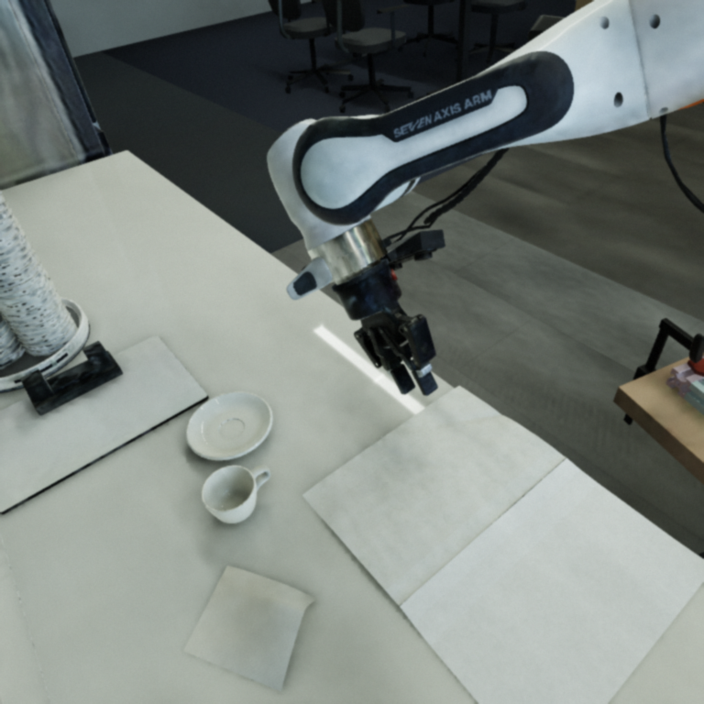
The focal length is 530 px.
**Question:** From where the camera is, is the spot at pixel [556, 598] the more distant one compared to the black stand seen at [54, 390]?
**Answer:** No

**Question:** From where the camera is, is the small white saucer seen at [224, 422] the more distant one compared to the folded white paper seen at [628, 571]?
**Answer:** Yes

**Question:** From where the camera is, is the spot at pixel [58, 655] the more distant one compared to the small white cup seen at [227, 492]?
**Answer:** No

**Question:** From where the camera is, is the small off-white square sheet seen at [249, 621] the more distant one compared to the white flat board seen at [144, 385]?
**Answer:** No

**Question:** From where the camera is, is the spot at pixel [359, 257] the more distant one compared to the spot at pixel [563, 296]?
**Answer:** No

**Question:** From where this photo was taken, how far away is the spot at pixel [383, 662]? Tell me briefly.
**Answer:** It's roughly 523 millimetres from the lens.

